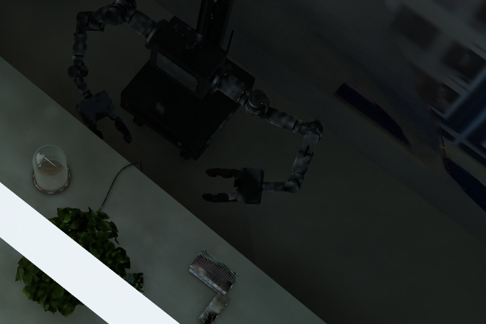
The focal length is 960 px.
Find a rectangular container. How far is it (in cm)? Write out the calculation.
Position in the image: (217, 276)
Edges: (195, 259), (231, 286)
Size in the image = √((231 − 195)² + (286 − 259)²) = 45 px
Physical size ≈ 20.3 cm
Depth = focal length × physical size ÷ size in the image = 960 × 20.3 ÷ 45 = 433.1 cm
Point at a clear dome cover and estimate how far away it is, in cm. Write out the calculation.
Position in the image: (50, 170)
Edges: (33, 169), (66, 166)
Size in the image = √((66 − 33)² + (169 − 166)²) = 33 px
Physical size ≈ 14.7 cm
Depth = focal length × physical size ÷ size in the image = 960 × 14.7 ÷ 33 = 427.6 cm
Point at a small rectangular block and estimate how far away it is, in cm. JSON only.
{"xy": [214, 309], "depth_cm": 430.7}
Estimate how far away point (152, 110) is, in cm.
502.0
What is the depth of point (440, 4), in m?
4.015
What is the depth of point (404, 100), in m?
4.773
